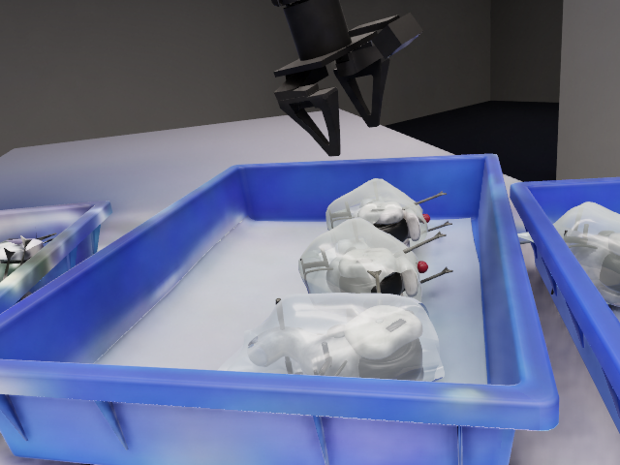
> What depth would a depth sensor at the camera report for pixel x=180, y=235 in centimeters? Roughly is fine. Leave out the unit.
67
> What depth would a depth sensor at the camera report for pixel x=203, y=239 in centimeters? Roughly is fine. Leave out the unit.
73
> What depth would a depth sensor at the camera report for pixel x=24, y=219 in centimeters? Roughly is fine. Leave out the unit.
74
> What depth would a depth sensor at the camera report for pixel x=618, y=186 in centimeters? Roughly is fine. Leave out the unit.
61
